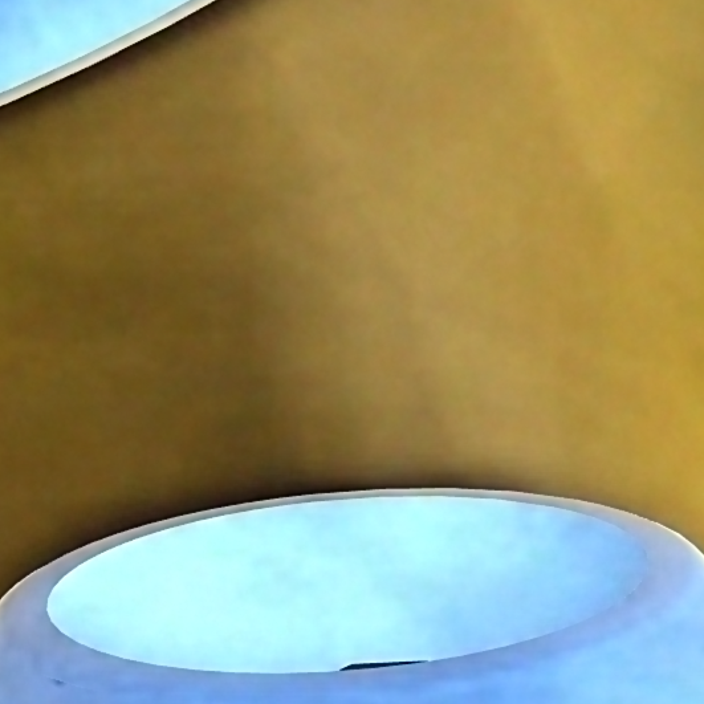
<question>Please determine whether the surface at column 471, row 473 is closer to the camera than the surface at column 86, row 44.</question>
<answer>no</answer>
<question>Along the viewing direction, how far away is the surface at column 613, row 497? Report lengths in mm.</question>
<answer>141 millimeters</answer>
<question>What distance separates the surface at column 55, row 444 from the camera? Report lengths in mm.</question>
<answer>127 millimeters</answer>
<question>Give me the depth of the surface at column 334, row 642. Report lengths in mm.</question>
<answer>135 millimeters</answer>
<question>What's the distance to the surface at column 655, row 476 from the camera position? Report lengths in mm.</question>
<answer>141 millimeters</answer>
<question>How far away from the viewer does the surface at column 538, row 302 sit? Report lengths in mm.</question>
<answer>134 millimeters</answer>
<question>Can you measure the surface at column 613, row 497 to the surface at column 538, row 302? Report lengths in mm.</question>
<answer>19 millimeters</answer>
